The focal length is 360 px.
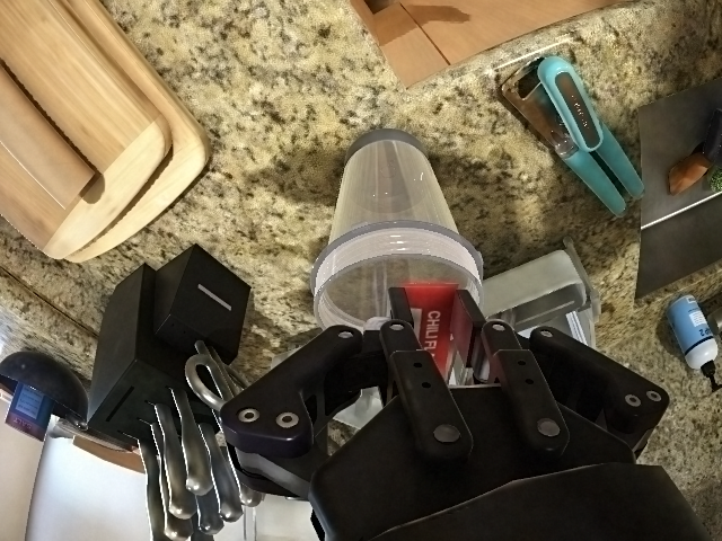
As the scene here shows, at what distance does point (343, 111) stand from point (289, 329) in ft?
1.110

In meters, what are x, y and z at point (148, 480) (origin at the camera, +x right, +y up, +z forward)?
(-0.197, -0.195, 0.253)

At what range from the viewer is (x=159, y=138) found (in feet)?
0.797

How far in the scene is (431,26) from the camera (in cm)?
45.8

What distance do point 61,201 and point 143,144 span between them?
0.092 metres

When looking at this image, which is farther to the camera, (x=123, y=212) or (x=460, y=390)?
(x=123, y=212)

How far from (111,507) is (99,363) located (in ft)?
5.264

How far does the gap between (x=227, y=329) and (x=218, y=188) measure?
15.3cm

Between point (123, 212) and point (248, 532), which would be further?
point (248, 532)

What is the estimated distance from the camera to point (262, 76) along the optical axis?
243mm

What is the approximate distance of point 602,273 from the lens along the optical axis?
417 millimetres

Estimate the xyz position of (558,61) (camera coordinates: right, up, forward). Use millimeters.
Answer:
(133, 141, 189)

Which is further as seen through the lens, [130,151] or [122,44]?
[130,151]

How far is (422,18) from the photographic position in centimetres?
51.5

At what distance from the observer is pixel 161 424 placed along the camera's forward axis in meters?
0.270

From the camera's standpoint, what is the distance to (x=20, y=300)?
12.04 inches

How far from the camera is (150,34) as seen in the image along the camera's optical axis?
20.4cm
